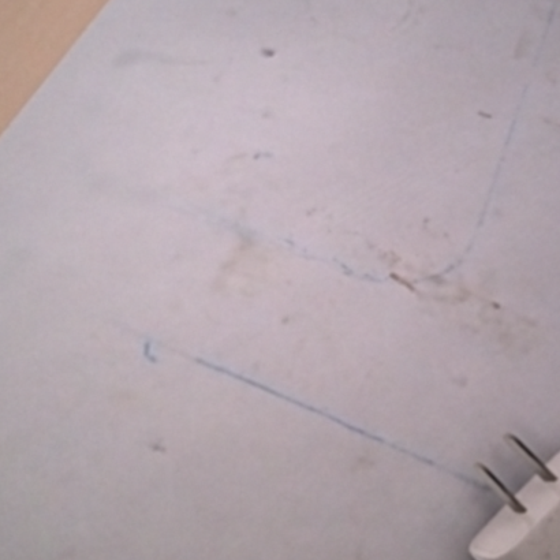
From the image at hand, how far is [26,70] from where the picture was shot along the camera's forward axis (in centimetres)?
25.0

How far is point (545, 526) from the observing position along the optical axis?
0.382 ft

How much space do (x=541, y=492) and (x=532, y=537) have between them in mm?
19

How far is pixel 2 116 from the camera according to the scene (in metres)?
0.24

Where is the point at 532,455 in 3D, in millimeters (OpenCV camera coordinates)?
(71, 50, 133)

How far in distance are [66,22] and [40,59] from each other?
2.9 centimetres

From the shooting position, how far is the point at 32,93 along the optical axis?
0.24m

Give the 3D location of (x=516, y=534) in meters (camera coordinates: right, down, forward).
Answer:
(0.060, 0.065, 0.119)

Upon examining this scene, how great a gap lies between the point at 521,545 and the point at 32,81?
0.29 meters

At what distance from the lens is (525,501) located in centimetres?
13.4

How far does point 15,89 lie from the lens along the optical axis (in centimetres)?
24.5

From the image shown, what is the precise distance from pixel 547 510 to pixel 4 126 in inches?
10.70

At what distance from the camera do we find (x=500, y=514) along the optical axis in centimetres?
13.9

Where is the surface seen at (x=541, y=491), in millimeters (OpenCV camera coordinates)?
(73, 59, 132)

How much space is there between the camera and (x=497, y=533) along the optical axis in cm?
12.9

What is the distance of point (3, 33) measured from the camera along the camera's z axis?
262 millimetres
